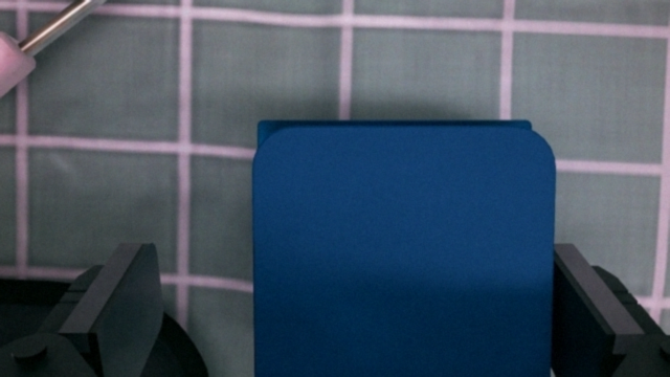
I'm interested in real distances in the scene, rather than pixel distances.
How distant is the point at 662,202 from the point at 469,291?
0.091 meters

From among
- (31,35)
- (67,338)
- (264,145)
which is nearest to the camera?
(67,338)

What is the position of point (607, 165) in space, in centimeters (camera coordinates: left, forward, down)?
(-7.9, 18.4, -0.7)

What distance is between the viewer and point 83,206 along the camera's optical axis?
18.7 cm

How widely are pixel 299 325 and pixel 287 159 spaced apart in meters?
0.033

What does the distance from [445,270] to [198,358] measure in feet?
0.303

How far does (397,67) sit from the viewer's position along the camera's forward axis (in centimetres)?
18.3

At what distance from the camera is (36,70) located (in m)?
0.184

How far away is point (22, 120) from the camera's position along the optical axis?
0.185 m

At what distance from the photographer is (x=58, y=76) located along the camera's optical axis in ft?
0.605

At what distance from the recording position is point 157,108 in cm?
18.5

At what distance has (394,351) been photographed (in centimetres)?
12.8

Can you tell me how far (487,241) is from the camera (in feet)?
0.413

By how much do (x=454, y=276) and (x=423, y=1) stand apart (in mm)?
90

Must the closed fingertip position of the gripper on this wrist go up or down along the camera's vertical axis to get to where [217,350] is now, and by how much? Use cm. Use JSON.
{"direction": "down", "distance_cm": 3.0}

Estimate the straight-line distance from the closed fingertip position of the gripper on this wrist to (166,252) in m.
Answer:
0.064

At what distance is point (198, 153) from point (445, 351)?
0.312 ft

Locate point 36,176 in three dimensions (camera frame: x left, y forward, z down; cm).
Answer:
(8.8, 18.6, -0.4)

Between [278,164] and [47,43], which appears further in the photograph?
[47,43]

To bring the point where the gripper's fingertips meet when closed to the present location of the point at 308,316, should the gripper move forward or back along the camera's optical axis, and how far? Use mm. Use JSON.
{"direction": "back", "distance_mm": 24}

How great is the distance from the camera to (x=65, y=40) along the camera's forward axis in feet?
0.602

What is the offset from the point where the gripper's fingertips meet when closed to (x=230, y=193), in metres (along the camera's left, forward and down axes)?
(0.033, 0.035, -0.017)

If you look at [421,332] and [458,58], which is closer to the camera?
[421,332]

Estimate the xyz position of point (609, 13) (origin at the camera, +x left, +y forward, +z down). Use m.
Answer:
(-0.078, 0.181, -0.050)

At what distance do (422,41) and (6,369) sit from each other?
13.3cm

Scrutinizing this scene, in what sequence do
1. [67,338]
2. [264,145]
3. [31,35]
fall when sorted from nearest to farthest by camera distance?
[67,338], [264,145], [31,35]

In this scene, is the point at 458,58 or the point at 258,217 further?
the point at 458,58
